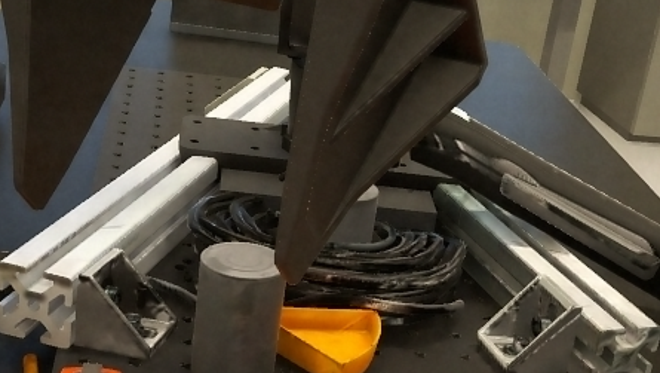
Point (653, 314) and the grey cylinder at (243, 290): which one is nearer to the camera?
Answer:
The grey cylinder at (243, 290)
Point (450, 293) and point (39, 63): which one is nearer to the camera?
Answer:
Point (39, 63)
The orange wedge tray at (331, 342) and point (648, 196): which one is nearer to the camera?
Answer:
The orange wedge tray at (331, 342)
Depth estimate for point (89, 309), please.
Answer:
595 millimeters
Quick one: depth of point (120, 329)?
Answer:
594 millimeters
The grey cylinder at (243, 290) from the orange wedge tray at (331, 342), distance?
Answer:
85 millimeters
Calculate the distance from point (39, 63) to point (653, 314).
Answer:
550 millimeters
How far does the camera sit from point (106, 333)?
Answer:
597 millimeters
